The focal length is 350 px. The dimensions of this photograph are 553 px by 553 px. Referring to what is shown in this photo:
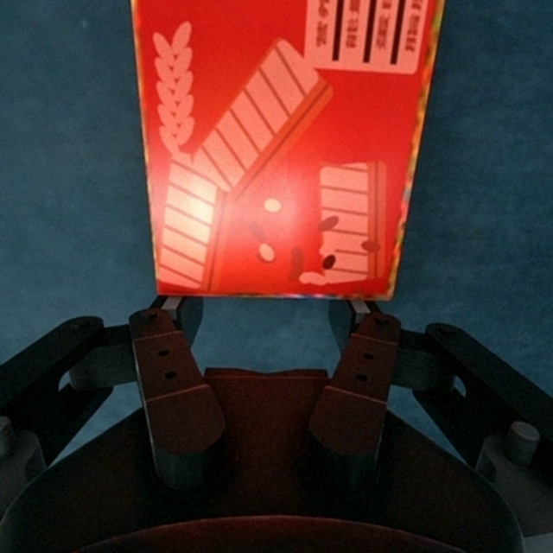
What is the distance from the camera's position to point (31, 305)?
0.600 feet

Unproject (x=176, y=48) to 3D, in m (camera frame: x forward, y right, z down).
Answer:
(0.099, -0.028, -0.064)

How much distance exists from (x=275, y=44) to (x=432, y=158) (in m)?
0.10

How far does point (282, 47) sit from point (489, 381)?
0.341 ft

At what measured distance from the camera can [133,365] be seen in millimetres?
107

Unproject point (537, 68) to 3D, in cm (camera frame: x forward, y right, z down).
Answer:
(14.7, 11.0, -8.7)

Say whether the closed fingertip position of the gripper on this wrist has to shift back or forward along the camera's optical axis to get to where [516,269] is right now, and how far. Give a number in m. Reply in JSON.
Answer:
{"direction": "forward", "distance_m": 0.025}

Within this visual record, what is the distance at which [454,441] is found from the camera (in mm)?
96

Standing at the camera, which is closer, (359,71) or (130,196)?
(359,71)

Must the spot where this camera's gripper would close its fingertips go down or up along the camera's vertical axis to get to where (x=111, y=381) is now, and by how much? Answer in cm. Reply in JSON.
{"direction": "down", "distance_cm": 2.3}

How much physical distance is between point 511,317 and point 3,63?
267 millimetres

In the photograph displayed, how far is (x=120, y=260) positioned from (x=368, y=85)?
13.6cm

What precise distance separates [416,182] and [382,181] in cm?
6.1

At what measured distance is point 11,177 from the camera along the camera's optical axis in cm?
16.0

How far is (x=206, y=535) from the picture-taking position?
27 millimetres

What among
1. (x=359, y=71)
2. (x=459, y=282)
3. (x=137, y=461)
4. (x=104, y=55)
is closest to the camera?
(x=137, y=461)

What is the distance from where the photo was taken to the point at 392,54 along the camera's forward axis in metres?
0.10

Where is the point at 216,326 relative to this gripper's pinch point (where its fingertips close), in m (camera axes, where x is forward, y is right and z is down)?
(0.034, -0.028, 0.017)

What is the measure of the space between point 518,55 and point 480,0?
27 millimetres

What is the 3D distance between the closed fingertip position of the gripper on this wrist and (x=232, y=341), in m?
0.05

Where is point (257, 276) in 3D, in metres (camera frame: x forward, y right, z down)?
(0.123, -0.007, 0.000)

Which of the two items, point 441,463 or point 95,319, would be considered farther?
point 95,319

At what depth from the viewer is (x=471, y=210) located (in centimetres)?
16.8

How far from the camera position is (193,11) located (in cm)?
9.6

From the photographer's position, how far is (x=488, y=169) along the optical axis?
0.530 ft

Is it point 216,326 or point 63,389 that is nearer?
point 63,389

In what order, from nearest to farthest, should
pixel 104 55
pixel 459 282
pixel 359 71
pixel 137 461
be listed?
pixel 137 461 < pixel 359 71 < pixel 104 55 < pixel 459 282
